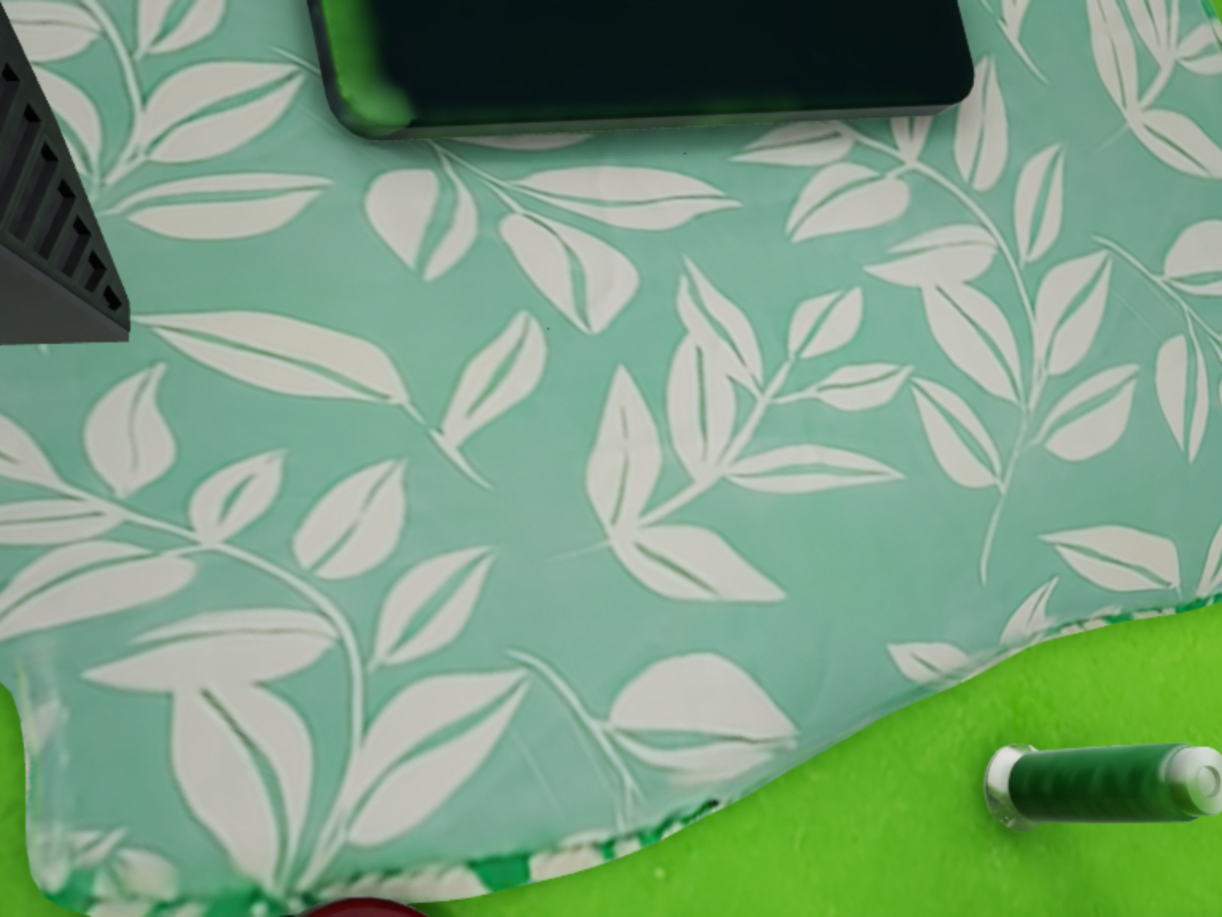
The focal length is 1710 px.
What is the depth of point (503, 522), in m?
0.37
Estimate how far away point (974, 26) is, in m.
0.47
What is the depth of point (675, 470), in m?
0.39
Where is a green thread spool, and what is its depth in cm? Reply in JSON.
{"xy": [1057, 788], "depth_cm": 40.5}
